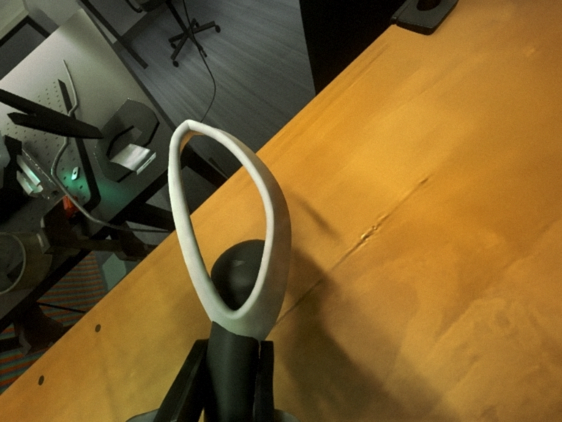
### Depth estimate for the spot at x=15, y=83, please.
I'd estimate 55.2 cm.

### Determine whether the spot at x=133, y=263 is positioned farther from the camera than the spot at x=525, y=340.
Yes.

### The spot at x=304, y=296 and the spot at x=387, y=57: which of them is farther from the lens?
The spot at x=387, y=57 is further.

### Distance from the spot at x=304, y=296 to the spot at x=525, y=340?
Somewhere around 13.3 cm.

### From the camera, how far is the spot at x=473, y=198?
Close to 13.3 cm.

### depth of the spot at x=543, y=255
Around 11.4 cm.

